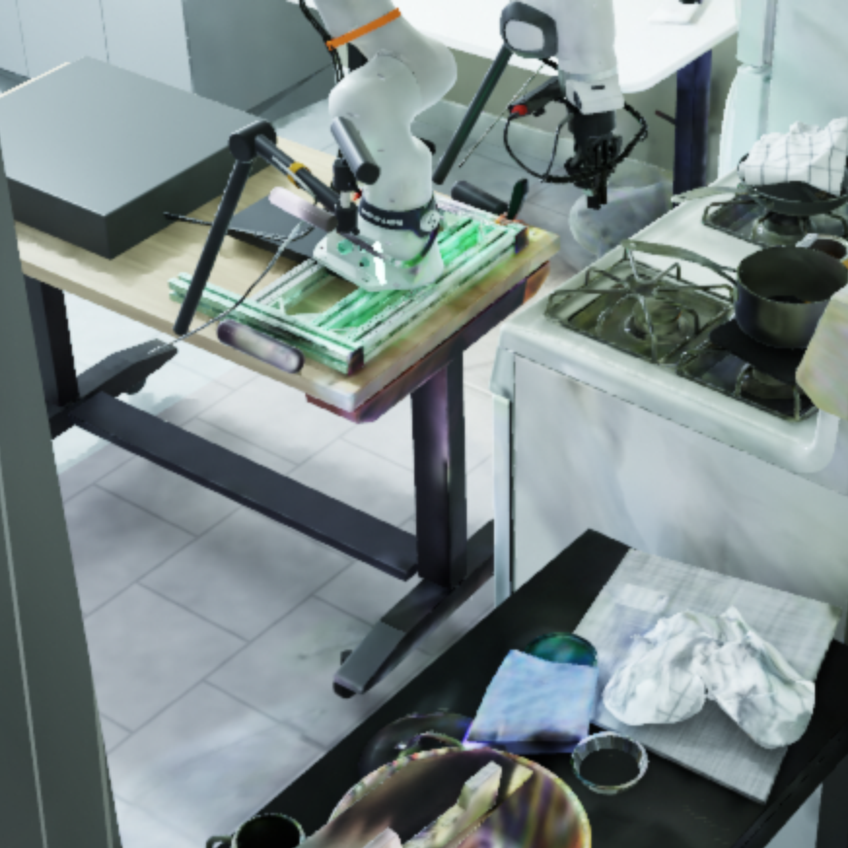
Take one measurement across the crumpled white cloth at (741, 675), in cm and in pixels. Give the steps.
Actual span ≈ 23.3 cm
Endpoints: (637, 657), (814, 688)
Span in pixels = √((814 − 637)² + (688 − 657)²) = 180 px
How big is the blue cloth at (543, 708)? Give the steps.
Actual span ≈ 13.9 cm
Endpoints: (484, 695), (588, 718)
Span in pixels = √((588 − 484)² + (718 − 695)²) = 107 px
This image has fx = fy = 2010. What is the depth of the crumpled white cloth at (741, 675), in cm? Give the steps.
Distance = focal length × actual span / span in pixels = 2010 × 23.3 / 180 = 260.2 cm
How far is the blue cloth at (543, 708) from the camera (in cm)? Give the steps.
Distance = focal length × actual span / span in pixels = 2010 × 13.9 / 107 = 261.1 cm
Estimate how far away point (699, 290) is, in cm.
313.6
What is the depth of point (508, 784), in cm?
227.6
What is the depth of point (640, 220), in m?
4.856
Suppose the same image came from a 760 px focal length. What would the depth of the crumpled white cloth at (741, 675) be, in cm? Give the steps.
Distance = focal length × actual span / span in pixels = 760 × 23.3 / 180 = 98.4 cm
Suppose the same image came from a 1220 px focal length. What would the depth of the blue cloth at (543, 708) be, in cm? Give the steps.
Distance = focal length × actual span / span in pixels = 1220 × 13.9 / 107 = 158.5 cm
